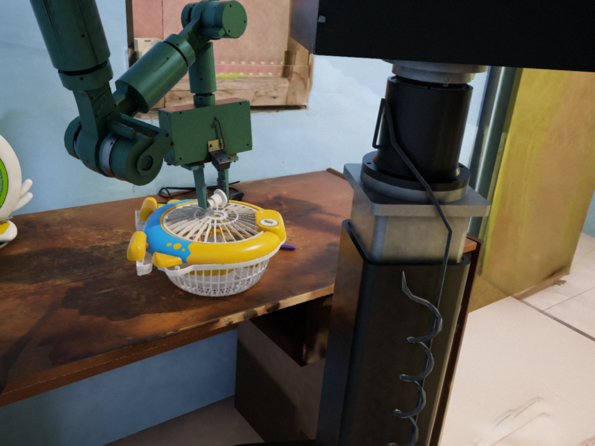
Prompt: What is the Euclidean distance between the surface at 52,280 and the white fan cage near 206,274 in centimetres? Reply in plain English.
Response: The vector from the surface at 52,280 to the white fan cage near 206,274 has a length of 27.4 centimeters.

Prompt: Compute the depth of the white fan cage near 206,274 in camera coordinates. Give it in centimetres. Reply in plain English.
Response: In camera coordinates, the white fan cage near 206,274 has a depth of 103.1 centimeters.

Prompt: Could you estimate how far the surface at 42,363 is from the camera in centimetres? Reply in plain English.
Response: The surface at 42,363 has a depth from the camera of 82.1 centimeters.

Prompt: Now find how far the surface at 76,263 is from the surface at 441,145. Give it in centimetres. Reply in plain English.
Response: The straight-line distance between the surface at 441,145 and the surface at 76,263 is 74.5 centimeters.

